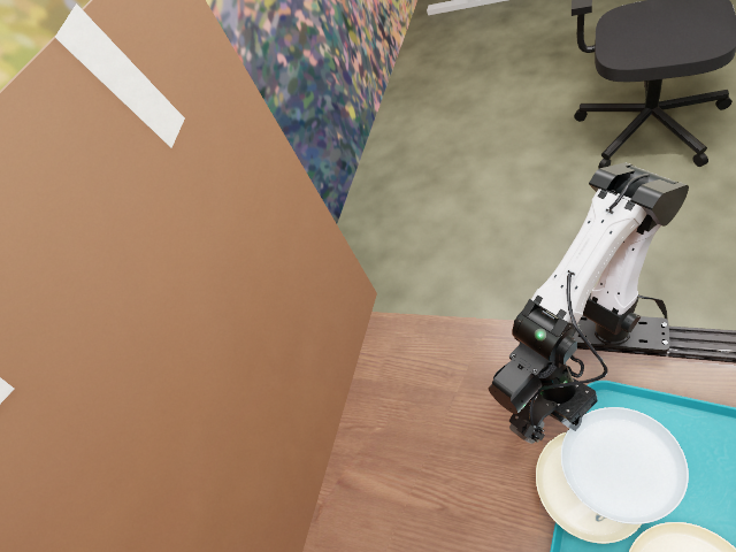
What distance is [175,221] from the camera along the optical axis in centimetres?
65.4

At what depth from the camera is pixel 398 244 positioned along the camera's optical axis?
2334 mm

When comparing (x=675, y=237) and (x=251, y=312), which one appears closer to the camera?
(x=251, y=312)

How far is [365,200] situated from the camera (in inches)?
101.73

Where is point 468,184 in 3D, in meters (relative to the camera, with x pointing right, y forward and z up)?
(0.498, 2.404, 0.451)

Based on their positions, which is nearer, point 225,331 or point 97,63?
point 97,63

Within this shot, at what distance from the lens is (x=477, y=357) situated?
3.554ft

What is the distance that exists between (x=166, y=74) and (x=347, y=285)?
0.601 meters

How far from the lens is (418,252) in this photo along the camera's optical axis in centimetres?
226.7

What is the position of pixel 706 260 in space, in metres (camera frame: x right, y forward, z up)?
(1.260, 1.788, 0.058)

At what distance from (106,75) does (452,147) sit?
7.276ft

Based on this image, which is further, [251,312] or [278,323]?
[278,323]

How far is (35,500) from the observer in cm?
50.0

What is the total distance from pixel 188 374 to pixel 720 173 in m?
2.206

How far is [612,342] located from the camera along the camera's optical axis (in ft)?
3.122

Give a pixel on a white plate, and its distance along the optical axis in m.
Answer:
[611,476], 0.789 m

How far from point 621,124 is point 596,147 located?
0.182m

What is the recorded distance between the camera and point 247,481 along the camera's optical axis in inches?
31.87
